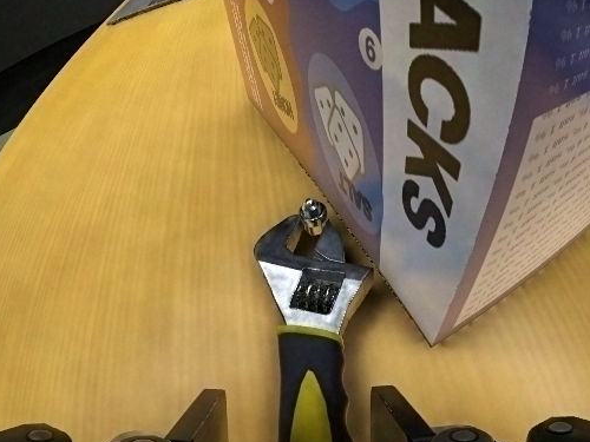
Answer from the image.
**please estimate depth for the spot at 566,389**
11.1 cm, roughly.

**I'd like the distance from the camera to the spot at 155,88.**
The camera is 35.0 cm from the spot at 155,88.

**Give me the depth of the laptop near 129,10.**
Roughly 68.5 cm from the viewpoint.

